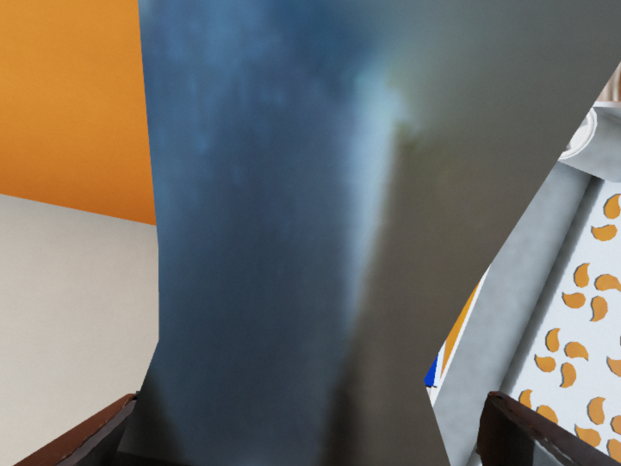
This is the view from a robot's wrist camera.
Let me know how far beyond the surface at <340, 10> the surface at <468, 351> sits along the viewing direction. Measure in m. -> 0.129 m
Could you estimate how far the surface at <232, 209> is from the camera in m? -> 0.061 m
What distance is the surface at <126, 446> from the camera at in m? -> 0.070 m
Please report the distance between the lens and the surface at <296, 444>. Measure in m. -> 0.069 m
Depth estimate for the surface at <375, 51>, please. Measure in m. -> 0.056 m
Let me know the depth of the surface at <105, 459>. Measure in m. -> 0.073 m
